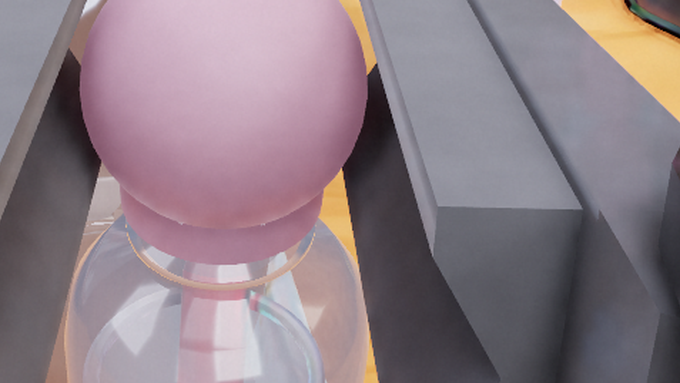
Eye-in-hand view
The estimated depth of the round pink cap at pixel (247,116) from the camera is 9.5cm.
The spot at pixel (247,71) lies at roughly 9.5cm from the camera.
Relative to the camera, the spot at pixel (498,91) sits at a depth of 7.6cm.
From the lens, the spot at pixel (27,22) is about 8.3cm away.
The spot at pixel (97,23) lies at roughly 10.1cm from the camera.
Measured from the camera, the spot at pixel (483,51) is 8.3cm away.
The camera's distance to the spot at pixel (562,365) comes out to 6.5cm.
